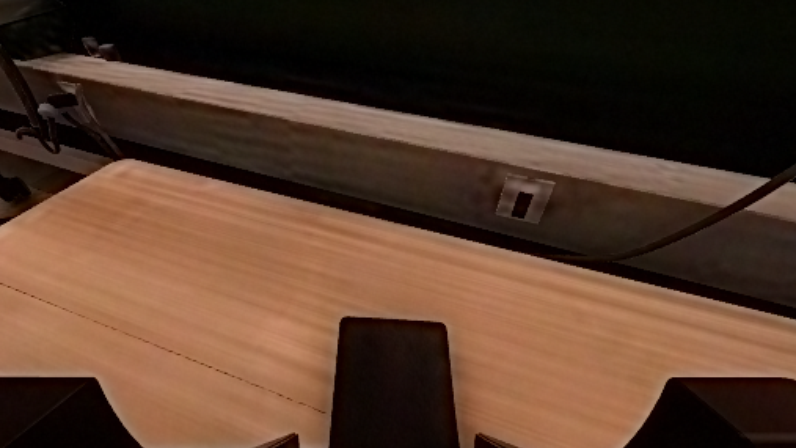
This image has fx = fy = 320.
Aiming the tool tip at point (430, 412) without moving forward requires 0.019 metres to the right and 0.006 metres up.
The in-plane displacement between the gripper axis and point (573, 290) amounts to 0.127 metres to the right and 0.019 metres up.
The lateral offset of point (605, 363) from the gripper fingertips is 0.124 metres to the right.
For the fingertips to be even with point (605, 363), the arm must advance 0.051 metres.
Projected onto the approach axis, the distance from the fingertips to point (573, 290) comes to 0.094 metres.
